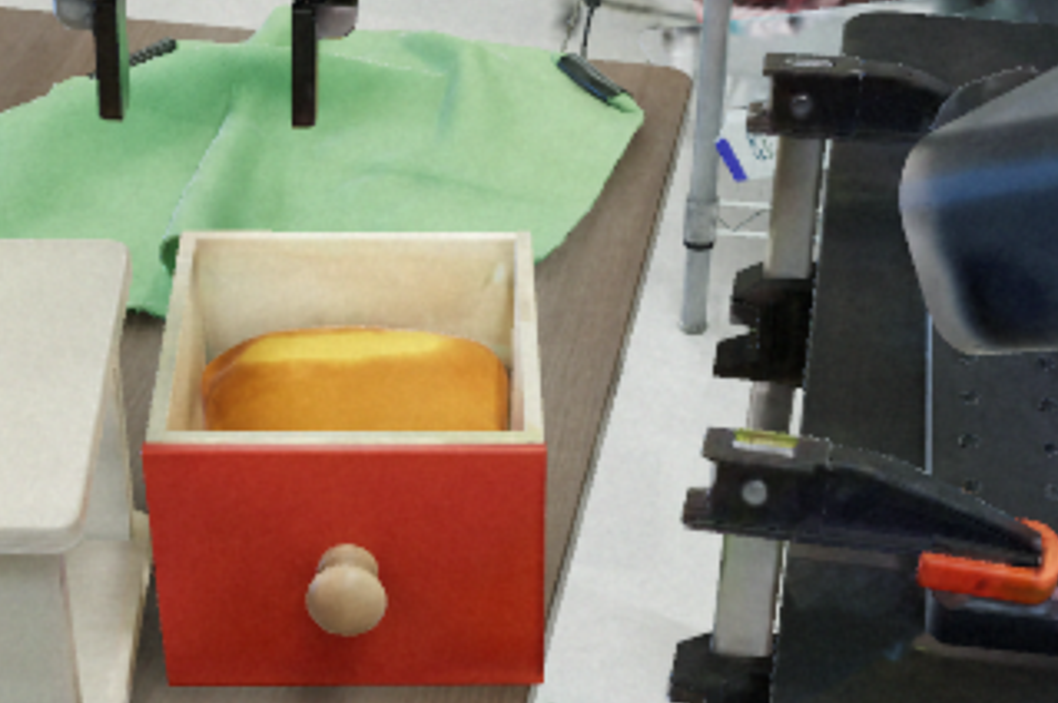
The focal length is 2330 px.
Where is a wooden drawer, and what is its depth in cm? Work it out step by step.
Pixel: (333, 548)
Edge pixels: (142, 459), (546, 459)
Apparent span = 546 - 142 = 404 px
Physical span ≈ 11.5 cm
Distance from the camera = focal length × physical span / apparent span = 2330 × 11.5 / 404 = 66.3 cm
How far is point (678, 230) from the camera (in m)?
2.42
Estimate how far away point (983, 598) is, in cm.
66.7
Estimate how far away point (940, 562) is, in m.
0.66
